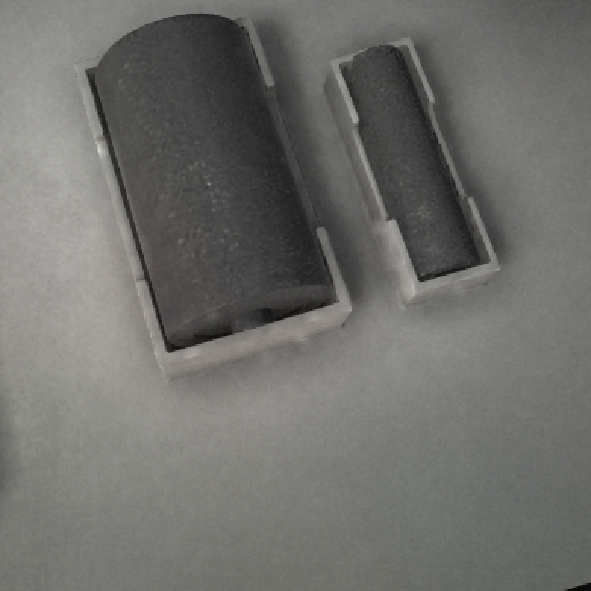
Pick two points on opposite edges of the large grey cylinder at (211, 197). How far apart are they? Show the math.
Actual span ≈ 6.1 cm
Opposite edges: (155, 21), (254, 328)
Span in pixels = sqrt((254 - 155)^2 + (328 - 21)^2) = 323 px
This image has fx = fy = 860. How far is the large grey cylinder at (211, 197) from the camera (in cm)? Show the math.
Distance = focal length * actual span / span in pixels = 860 * 6.1 / 323 = 16.2 cm
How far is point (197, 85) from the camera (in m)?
0.161
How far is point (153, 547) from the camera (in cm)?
17.4
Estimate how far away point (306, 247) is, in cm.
15.9
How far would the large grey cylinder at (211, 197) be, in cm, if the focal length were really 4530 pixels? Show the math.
Distance = focal length * actual span / span in pixels = 4530 * 6.1 / 323 = 85.6 cm
